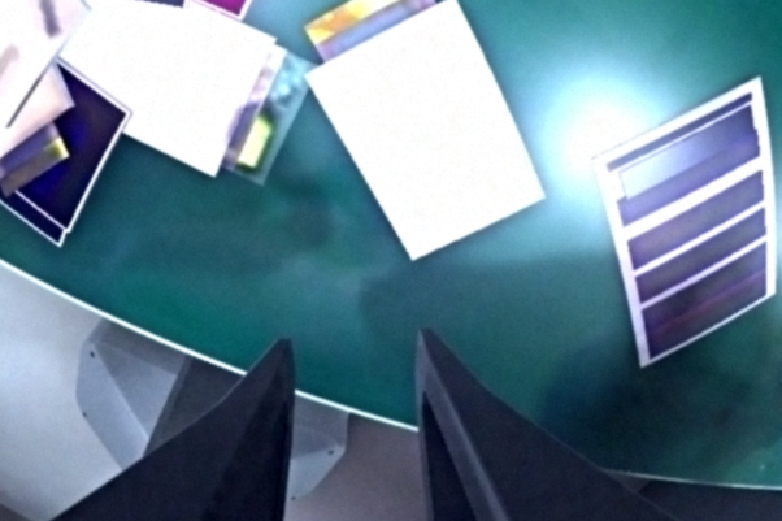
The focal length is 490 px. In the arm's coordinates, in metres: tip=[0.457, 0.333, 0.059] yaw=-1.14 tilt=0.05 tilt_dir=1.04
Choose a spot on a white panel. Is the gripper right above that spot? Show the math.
White panel: pixel (378, 99)
Spot straight below the gripper: (360, 259)
Offset right in the image: about 0.005 m
Offset up in the image: about 0.051 m
Image right, in the arm's axes = (cos(yaw), sin(yaw)) = (cos(-1.14), sin(-1.14)) = (0.418, -0.909)
Image up, in the arm's axes = (-sin(yaw), cos(yaw)) = (0.909, 0.418)
Move = offset right * image right + offset up * image up = 0.005 * (0.418, -0.909) + 0.051 * (0.909, 0.418) = (0.048, 0.017) m
Target = tip + move = (0.457, 0.333) + (0.048, 0.017) = (0.505, 0.350) m
Length of the move = sqrt(0.048^2 + 0.017^2) = 0.051 m
Lined up (within 0.02 m)? 0.051 >= 0.02, so no
